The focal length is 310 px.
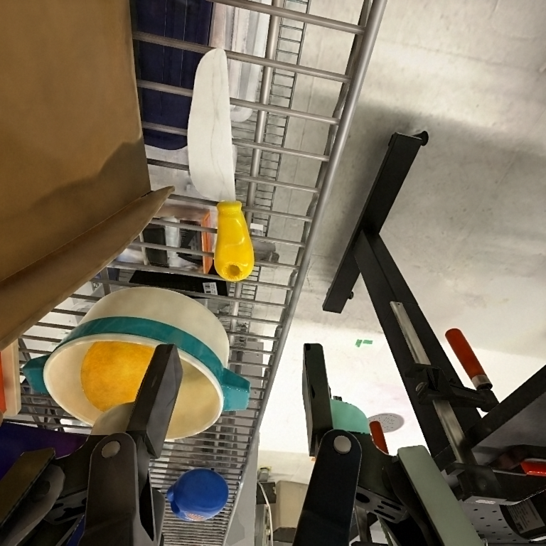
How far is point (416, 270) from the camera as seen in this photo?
1.119 meters

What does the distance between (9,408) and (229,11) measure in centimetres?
59.0

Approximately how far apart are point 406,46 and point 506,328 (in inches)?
45.67

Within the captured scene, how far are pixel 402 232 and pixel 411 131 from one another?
12.58 inches

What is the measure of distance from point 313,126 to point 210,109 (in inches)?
29.96

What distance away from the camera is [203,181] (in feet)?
0.598

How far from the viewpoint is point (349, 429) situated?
0.099m

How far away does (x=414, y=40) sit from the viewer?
726mm

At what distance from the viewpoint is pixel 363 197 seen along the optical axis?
3.145ft

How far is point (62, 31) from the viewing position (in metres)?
0.097

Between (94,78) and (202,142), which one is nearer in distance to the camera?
(94,78)

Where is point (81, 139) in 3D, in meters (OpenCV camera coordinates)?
(-0.071, -0.049, 0.114)

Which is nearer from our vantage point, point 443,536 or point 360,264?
point 443,536

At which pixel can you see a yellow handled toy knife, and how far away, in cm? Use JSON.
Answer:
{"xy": [214, 116], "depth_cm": 16.4}

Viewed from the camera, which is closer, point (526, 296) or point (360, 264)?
point (360, 264)

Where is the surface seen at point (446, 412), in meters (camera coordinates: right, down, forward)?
(0.189, 0.152, 0.333)

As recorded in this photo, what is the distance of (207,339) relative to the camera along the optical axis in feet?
0.728

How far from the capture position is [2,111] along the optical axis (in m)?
0.079
